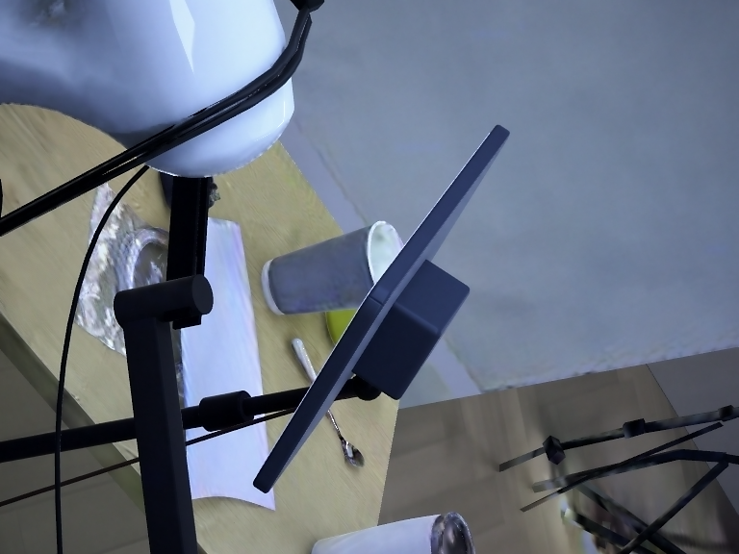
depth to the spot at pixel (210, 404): 7.2 feet
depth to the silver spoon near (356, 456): 9.3 feet
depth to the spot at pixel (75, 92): 4.8 feet
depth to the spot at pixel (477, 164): 7.1 feet
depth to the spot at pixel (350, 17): 11.8 feet
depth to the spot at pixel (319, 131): 12.4 feet
